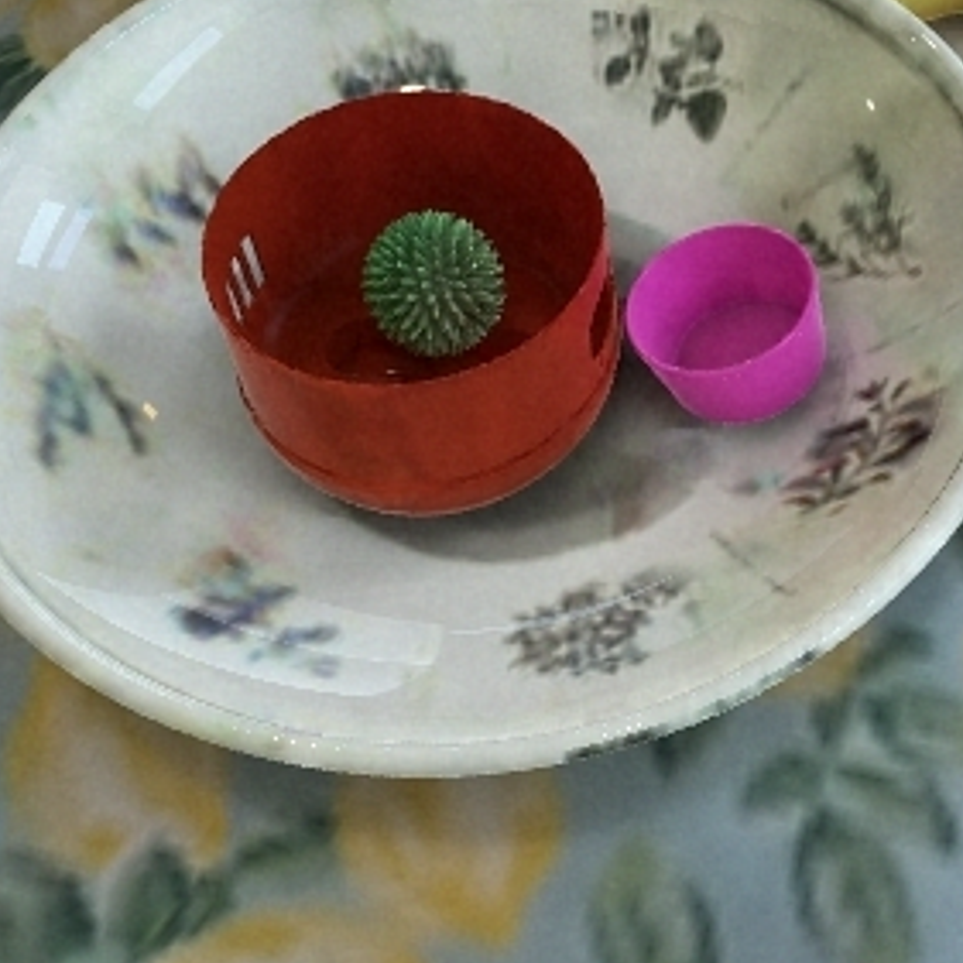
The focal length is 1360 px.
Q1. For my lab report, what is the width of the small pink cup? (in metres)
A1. 0.059

